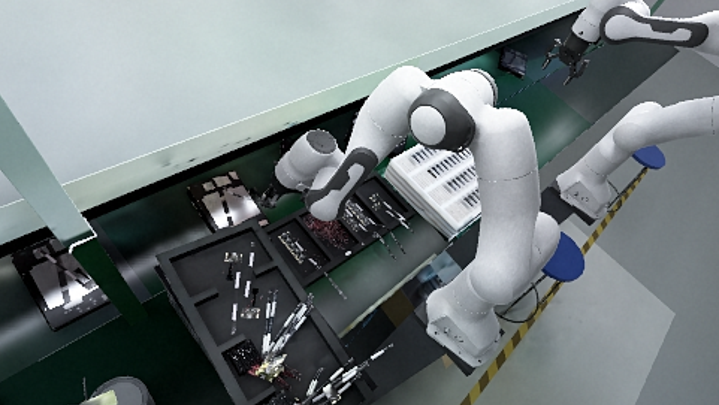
How far from the camera would you say the flat rectangular electronics at column 51, row 293 is? 0.99m
How far off is the black parts tray at column 296, row 229 from whoever took this picture? 1.25m
Is pixel column 404, row 93 nearer to the point the photo was taken from than pixel column 220, row 193? Reply YES or NO. YES
